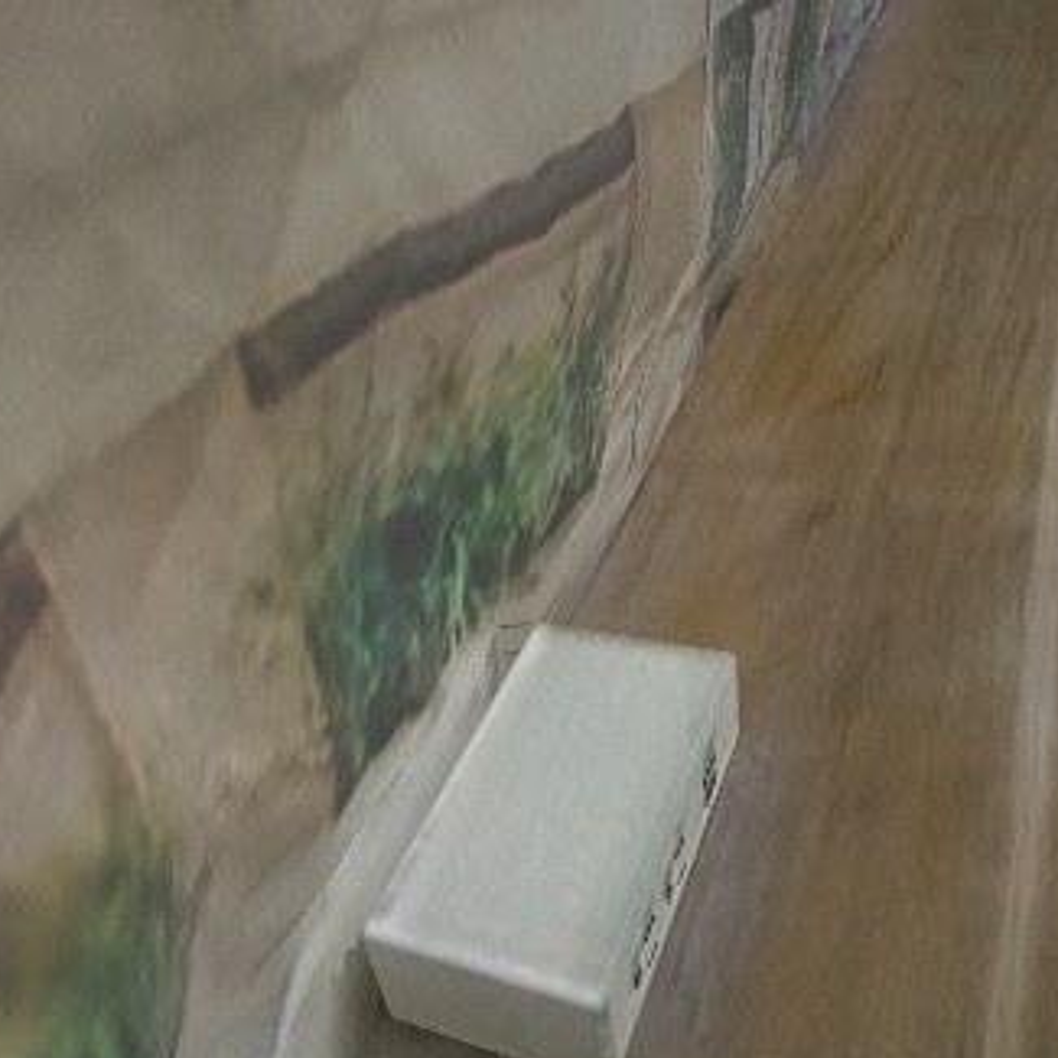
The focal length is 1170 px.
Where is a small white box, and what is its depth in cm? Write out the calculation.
Location: (597, 730)
Opposite edges: (477, 1044), (621, 635)
Size in pixels = sqrt((621 - 477)^2 + (1044 - 635)^2) = 434 px
True size ≈ 14.1 cm
Distance = focal length * true size / size in pixels = 1170 * 14.1 / 434 = 38.0 cm
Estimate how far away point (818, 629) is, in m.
0.455
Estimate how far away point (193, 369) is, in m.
0.222
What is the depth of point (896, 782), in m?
0.392
